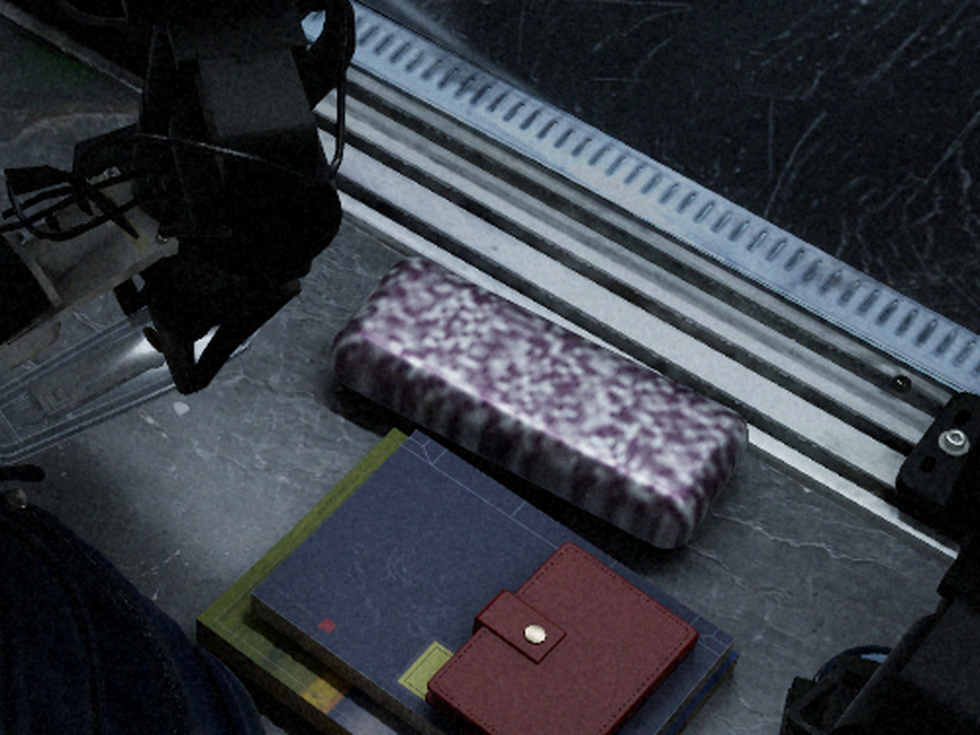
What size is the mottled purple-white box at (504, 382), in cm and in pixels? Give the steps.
Real span ≈ 19.7 cm
Edge pixels: (358, 309), (720, 491)
Apparent span = √((720 - 358)² + (491 - 309)²) = 405 px
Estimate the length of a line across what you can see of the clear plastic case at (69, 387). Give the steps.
Real span ≈ 3.8 cm
Edge pixels: (54, 356), (90, 428)
Apparent span = √((90 - 54)² + (428 - 356)²) = 80 px
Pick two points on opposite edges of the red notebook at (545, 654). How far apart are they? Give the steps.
Real span ≈ 8.1 cm
Edge pixels: (484, 608), (631, 718)
Apparent span = √((631 - 484)² + (718 - 608)²) = 184 px
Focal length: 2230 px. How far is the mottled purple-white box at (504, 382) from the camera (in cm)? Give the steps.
Distance from the camera = focal length × real span / apparent span = 2230 × 19.7 / 405 = 108.5 cm
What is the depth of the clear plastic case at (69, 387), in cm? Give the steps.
Distance from the camera = focal length × real span / apparent span = 2230 × 3.8 / 80 = 105.9 cm
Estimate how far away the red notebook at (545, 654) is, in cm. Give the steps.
Distance from the camera = focal length × real span / apparent span = 2230 × 8.1 / 184 = 98.2 cm
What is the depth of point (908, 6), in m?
1.269
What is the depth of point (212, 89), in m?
0.826
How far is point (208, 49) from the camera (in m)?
0.839
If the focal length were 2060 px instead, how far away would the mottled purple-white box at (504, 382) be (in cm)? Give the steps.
Distance from the camera = focal length × real span / apparent span = 2060 × 19.7 / 405 = 100.2 cm
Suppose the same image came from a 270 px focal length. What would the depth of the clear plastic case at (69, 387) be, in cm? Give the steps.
Distance from the camera = focal length × real span / apparent span = 270 × 3.8 / 80 = 12.8 cm
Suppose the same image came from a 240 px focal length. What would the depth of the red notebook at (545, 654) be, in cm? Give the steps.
Distance from the camera = focal length × real span / apparent span = 240 × 8.1 / 184 = 10.6 cm
